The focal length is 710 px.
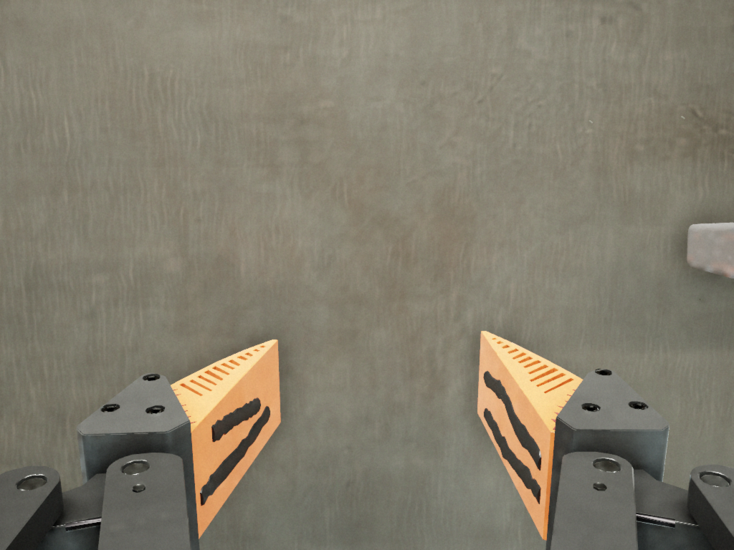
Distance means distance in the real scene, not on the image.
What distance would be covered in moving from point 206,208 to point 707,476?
5.89 inches

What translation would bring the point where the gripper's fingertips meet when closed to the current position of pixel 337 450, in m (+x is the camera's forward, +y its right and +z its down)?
(0.019, -0.011, 0.026)

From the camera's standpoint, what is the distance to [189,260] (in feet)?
0.701

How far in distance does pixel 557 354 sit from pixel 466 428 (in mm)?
37

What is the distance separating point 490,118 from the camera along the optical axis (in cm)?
21.3

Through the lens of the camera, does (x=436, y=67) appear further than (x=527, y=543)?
No

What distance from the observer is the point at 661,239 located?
222mm

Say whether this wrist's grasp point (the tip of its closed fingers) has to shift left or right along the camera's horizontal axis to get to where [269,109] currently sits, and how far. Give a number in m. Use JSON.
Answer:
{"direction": "left", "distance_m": 0.030}

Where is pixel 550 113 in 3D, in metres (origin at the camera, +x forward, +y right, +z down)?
(0.214, 0.055, -0.049)

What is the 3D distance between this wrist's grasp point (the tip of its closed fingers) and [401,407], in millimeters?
24

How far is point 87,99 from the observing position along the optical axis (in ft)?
0.672

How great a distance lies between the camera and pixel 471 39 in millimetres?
209

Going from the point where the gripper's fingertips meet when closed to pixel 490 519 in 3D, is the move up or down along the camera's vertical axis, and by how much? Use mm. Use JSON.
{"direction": "down", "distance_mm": 51}

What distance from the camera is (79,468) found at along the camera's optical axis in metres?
0.221

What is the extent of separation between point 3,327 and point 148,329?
4.3cm

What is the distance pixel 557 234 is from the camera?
0.720 feet

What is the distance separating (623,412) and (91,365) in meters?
0.155

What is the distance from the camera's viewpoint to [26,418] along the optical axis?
21.8 cm

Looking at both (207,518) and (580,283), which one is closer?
(207,518)

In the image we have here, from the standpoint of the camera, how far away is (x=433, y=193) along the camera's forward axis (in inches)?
8.47

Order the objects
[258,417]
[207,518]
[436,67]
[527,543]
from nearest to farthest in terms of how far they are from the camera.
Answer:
[207,518]
[258,417]
[436,67]
[527,543]

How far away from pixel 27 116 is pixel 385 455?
0.489 feet

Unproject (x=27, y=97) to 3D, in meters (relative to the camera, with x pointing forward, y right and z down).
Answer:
(0.204, -0.098, -0.051)

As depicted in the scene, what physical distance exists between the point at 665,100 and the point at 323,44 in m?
0.105

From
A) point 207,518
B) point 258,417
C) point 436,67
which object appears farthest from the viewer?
point 436,67

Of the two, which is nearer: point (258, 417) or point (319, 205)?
point (258, 417)

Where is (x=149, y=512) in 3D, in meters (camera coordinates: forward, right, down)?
(0.116, -0.036, 0.039)
